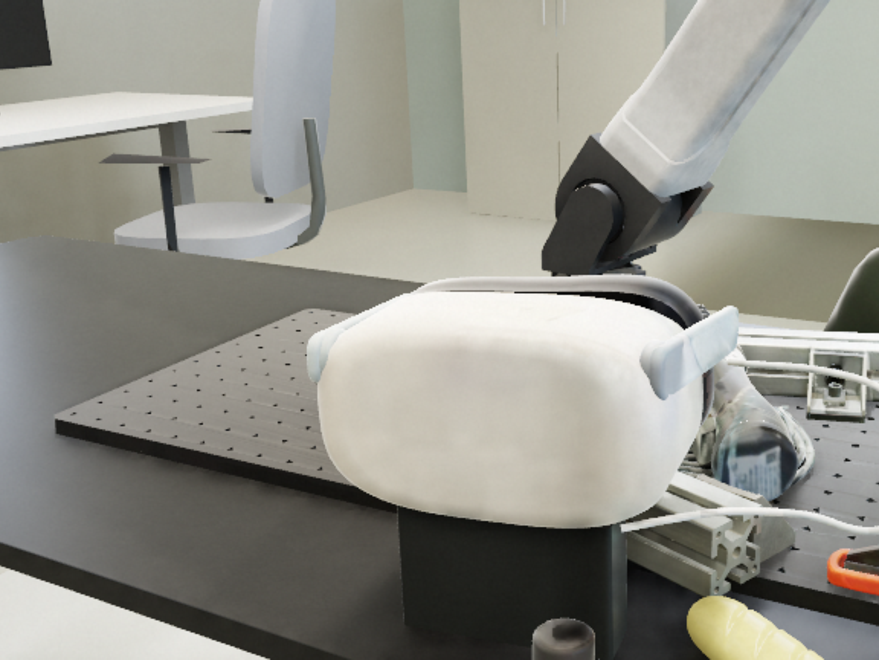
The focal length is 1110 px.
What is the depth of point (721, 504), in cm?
56.7
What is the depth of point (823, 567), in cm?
58.3
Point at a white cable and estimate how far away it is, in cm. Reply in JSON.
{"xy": [835, 523], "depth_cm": 49.4}
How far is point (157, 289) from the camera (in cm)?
118.4
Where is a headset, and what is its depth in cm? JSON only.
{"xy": [594, 367], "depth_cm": 47.1}
